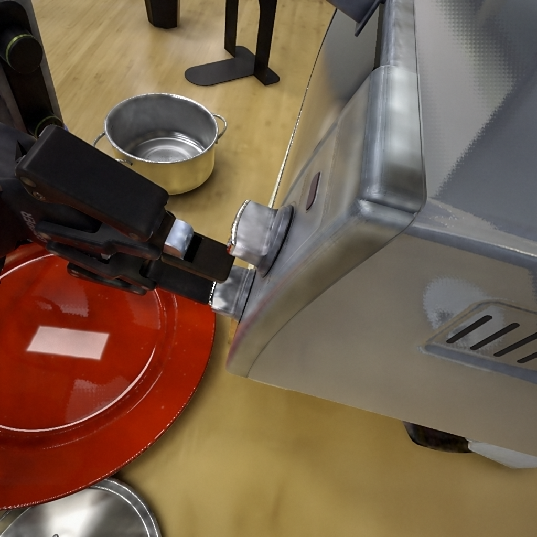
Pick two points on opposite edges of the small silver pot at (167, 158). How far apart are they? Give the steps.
Actual size ≈ 12.5 cm
Edge pixels: (113, 107), (213, 165)
Size in the image = √((213 - 113)² + (165 - 107)²) = 116 px
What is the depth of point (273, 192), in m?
0.346
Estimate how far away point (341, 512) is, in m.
0.267
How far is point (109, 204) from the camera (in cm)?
15.8
